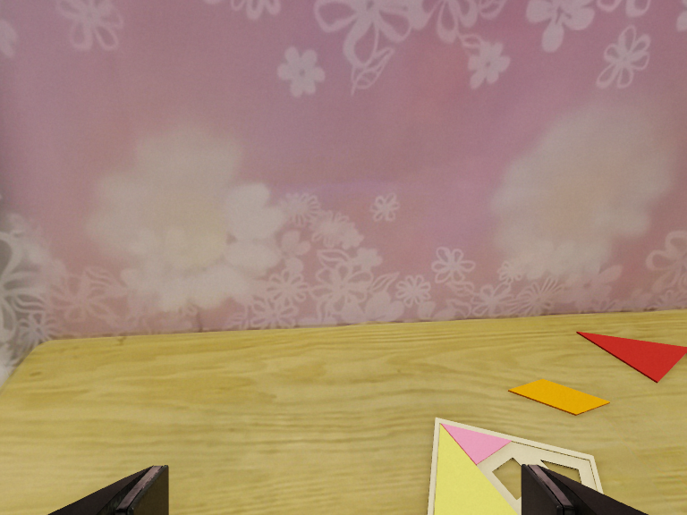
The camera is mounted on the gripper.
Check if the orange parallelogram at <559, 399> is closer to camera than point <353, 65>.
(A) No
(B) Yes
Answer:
A
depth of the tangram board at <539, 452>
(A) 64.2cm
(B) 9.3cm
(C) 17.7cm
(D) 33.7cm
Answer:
D
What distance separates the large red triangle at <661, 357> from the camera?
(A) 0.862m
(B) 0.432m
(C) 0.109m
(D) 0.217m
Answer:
B
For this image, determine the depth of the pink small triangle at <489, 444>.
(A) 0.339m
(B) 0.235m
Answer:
A
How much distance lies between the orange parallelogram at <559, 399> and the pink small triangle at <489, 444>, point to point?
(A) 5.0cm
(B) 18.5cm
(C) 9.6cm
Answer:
C
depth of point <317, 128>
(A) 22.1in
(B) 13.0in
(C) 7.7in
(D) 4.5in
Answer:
B
